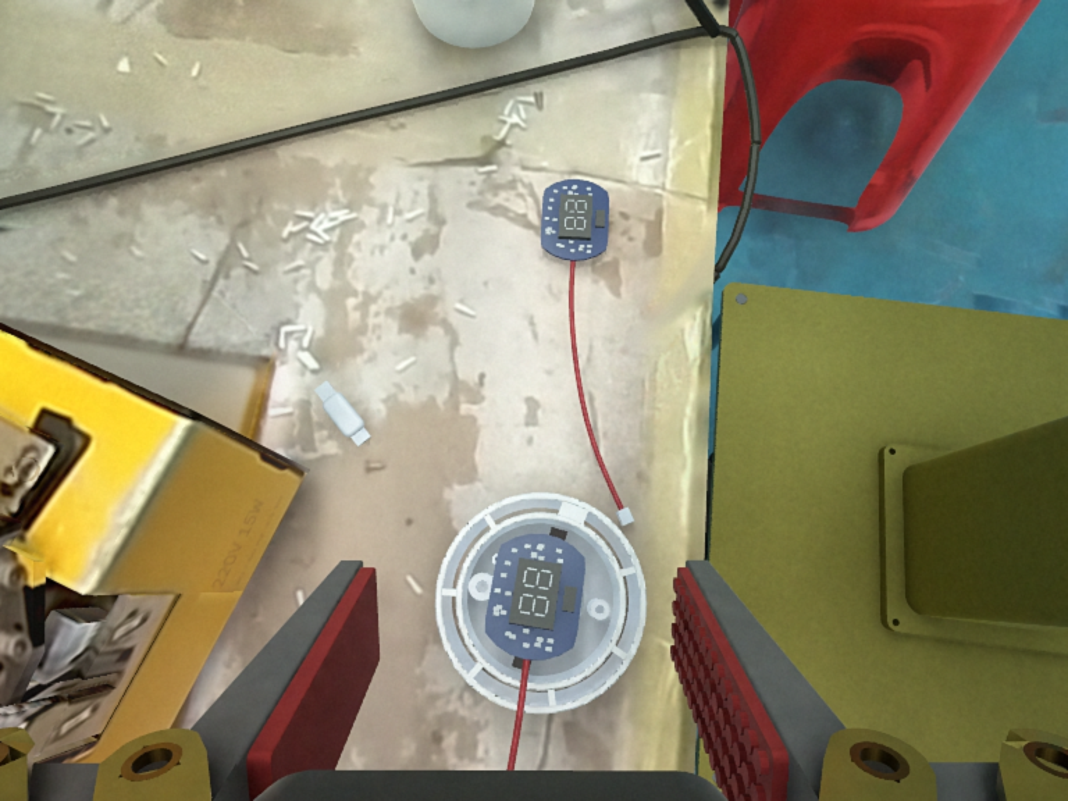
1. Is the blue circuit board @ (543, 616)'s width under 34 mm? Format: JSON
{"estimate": true}
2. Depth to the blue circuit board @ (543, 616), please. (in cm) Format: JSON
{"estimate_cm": 16.0}
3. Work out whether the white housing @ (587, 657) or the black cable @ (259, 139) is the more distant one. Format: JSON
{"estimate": "black cable"}
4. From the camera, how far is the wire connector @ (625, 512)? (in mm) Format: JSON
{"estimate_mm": 198}
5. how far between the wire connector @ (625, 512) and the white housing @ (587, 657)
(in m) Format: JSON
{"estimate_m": 0.044}
